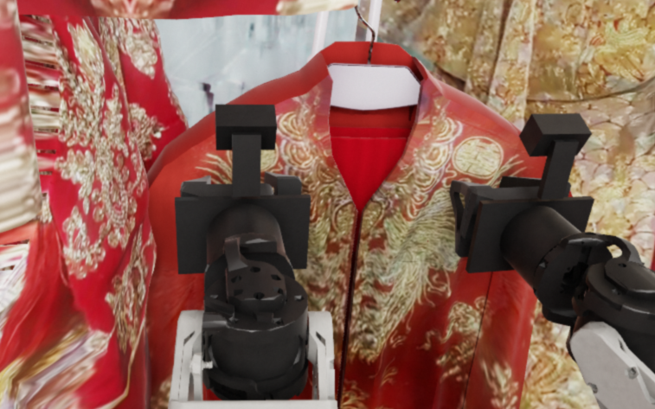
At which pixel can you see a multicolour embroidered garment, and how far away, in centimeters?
[55, 352], 48.3 centimeters

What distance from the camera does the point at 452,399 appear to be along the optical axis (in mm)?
763

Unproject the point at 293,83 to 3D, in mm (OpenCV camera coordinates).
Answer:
(-30, -108, 562)

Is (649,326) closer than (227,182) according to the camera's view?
Yes

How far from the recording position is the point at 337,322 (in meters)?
0.684

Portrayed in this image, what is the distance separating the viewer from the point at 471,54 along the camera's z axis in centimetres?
78.4

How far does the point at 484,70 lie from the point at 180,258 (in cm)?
46.0

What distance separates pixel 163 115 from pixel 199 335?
322 mm

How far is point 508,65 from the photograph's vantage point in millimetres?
732

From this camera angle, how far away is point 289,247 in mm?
501

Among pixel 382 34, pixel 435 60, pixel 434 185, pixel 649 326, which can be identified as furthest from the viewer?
pixel 382 34

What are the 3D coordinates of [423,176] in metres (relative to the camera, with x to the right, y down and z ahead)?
(0.090, -0.026, 0.592)

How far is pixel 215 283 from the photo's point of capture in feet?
1.257

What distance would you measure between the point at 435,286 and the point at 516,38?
0.979 ft

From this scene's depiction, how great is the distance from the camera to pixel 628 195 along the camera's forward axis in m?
0.718

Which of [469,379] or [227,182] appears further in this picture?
[469,379]

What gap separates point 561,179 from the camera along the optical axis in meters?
0.485

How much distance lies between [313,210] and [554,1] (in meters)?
0.359
